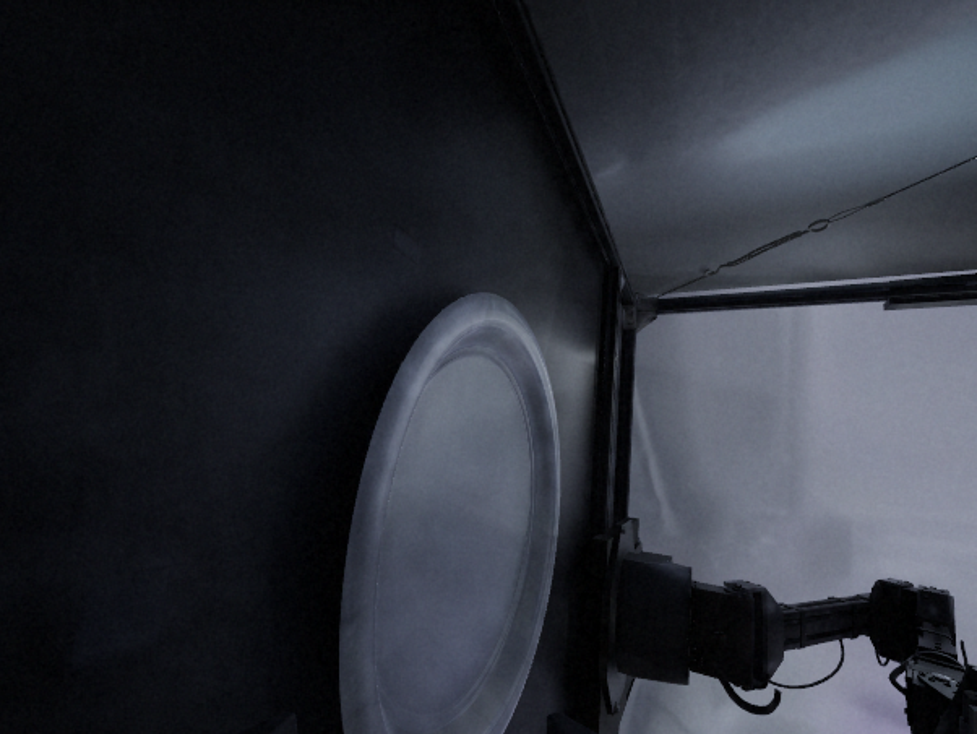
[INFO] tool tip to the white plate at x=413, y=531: 10.4 centimetres
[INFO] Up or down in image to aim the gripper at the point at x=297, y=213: up
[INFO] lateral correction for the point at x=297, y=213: left
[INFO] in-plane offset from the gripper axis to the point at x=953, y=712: right: 31.6 centimetres / down: 12.4 centimetres
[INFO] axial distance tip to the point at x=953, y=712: 16.5 centimetres
